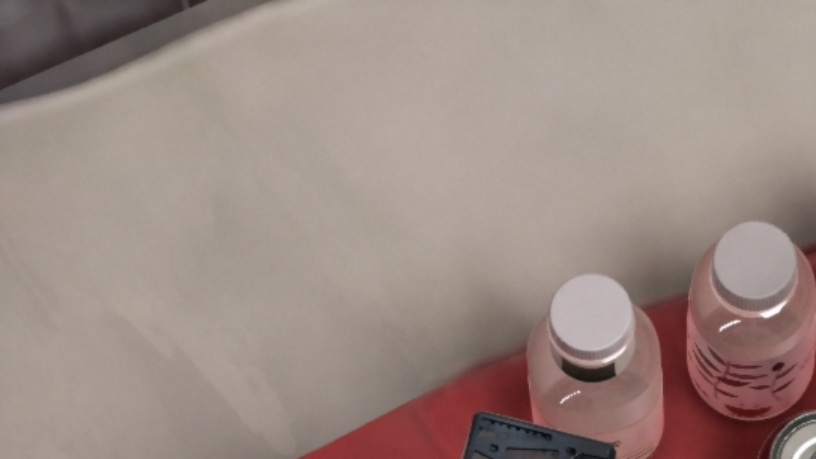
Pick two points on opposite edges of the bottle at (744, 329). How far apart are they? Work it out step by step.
True size ≈ 6.5 cm
Endpoints: (687, 327), (815, 333)
Size in pixels = √((815 - 687)² + (333 - 327)²) = 128 px
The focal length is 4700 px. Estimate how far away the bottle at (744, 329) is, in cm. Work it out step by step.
Depth = focal length · true size / size in pixels = 4700 · 6.5 / 128 = 238.7 cm
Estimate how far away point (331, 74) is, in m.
2.511
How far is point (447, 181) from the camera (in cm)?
249.3
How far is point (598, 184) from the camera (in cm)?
249.0
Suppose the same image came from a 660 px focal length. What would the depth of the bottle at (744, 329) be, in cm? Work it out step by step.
Depth = focal length · true size / size in pixels = 660 · 6.5 / 128 = 33.5 cm
